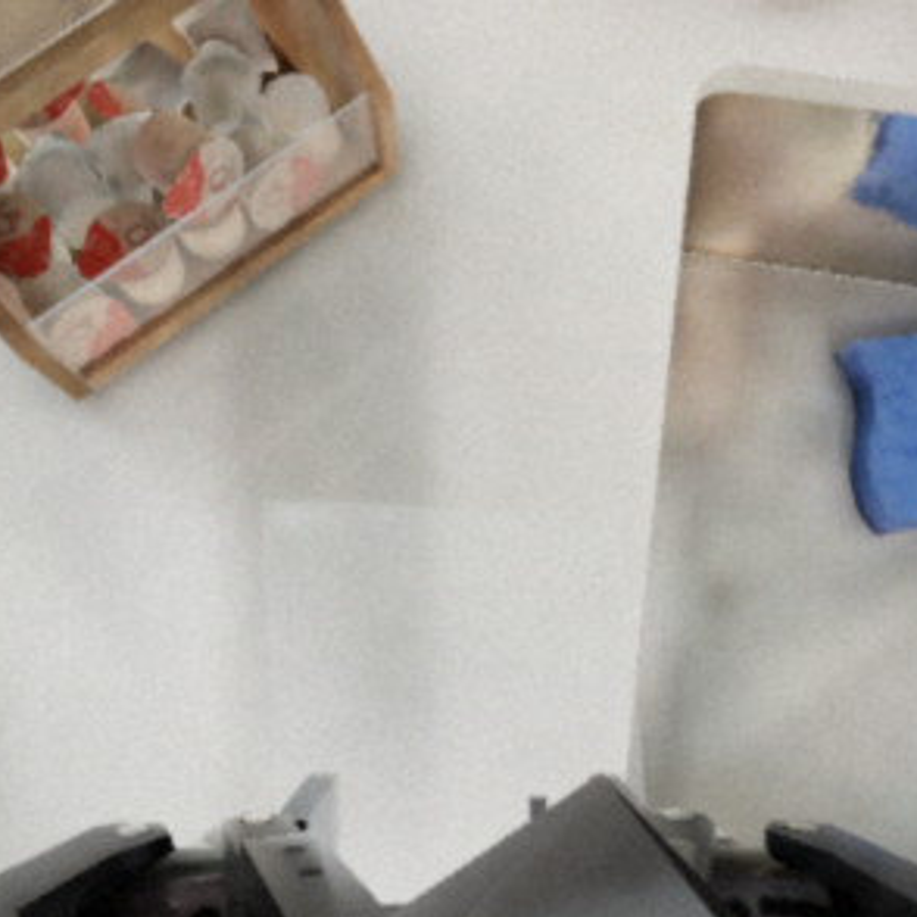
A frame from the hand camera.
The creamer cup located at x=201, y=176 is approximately 3.0 cm in width.
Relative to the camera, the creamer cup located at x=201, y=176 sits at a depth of 30.1 cm.
